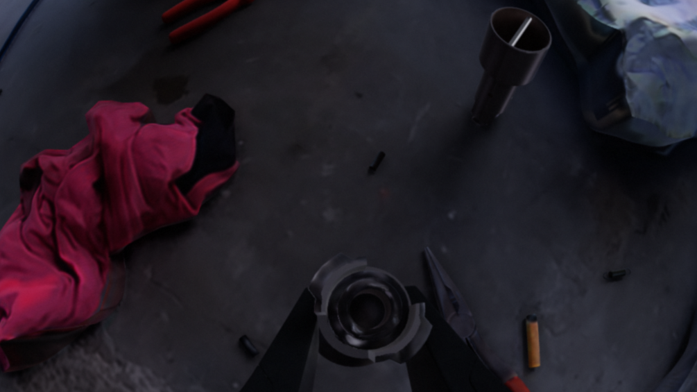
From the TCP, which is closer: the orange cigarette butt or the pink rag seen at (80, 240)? orange cigarette butt
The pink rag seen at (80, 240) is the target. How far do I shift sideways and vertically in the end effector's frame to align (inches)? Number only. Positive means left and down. 7.5, 2.6
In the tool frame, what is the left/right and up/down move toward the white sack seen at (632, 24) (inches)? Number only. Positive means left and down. -8.3, -3.5
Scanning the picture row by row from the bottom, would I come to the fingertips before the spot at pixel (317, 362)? No
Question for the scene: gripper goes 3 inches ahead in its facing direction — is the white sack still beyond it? Yes
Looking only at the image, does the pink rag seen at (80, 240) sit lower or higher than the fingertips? Higher
